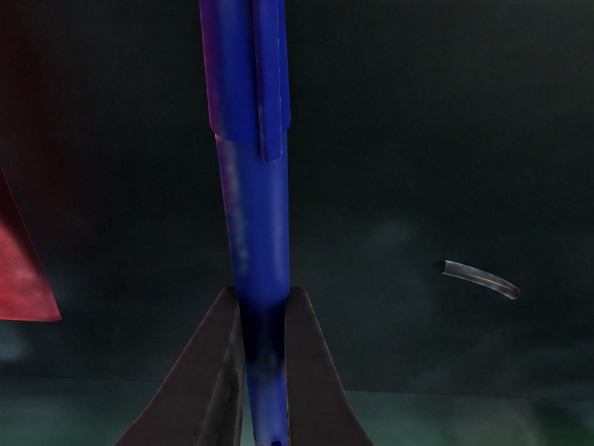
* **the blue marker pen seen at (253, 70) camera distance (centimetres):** 5.7
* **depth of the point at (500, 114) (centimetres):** 11.5
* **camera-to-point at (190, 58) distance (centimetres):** 10.7
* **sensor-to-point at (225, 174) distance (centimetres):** 6.9
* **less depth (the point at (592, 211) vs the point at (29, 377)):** point at (592, 211)
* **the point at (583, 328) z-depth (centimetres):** 16.6
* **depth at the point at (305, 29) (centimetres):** 10.3
